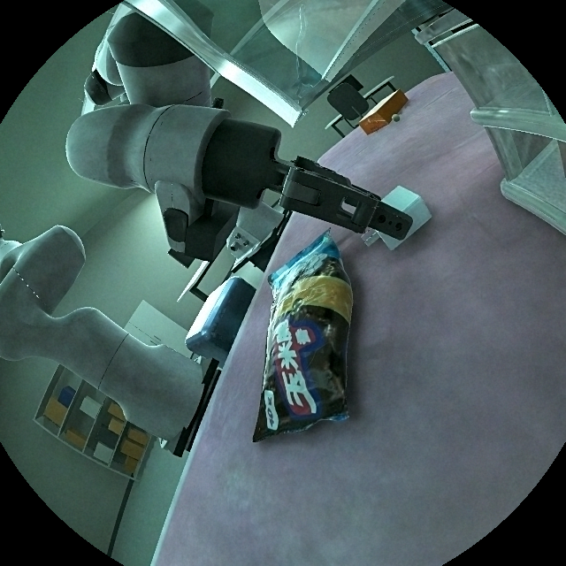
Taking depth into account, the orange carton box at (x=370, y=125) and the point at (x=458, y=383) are 673 mm apart.
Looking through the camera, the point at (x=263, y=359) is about 240 mm away.
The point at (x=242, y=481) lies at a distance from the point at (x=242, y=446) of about 36 mm.
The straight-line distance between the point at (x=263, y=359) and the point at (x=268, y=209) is 456 mm.
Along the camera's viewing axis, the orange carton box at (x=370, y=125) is 495 mm out.
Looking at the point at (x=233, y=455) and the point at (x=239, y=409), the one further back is the point at (x=239, y=409).
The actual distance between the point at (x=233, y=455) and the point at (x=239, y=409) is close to 53 mm.
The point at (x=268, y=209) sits 592 mm from the camera.
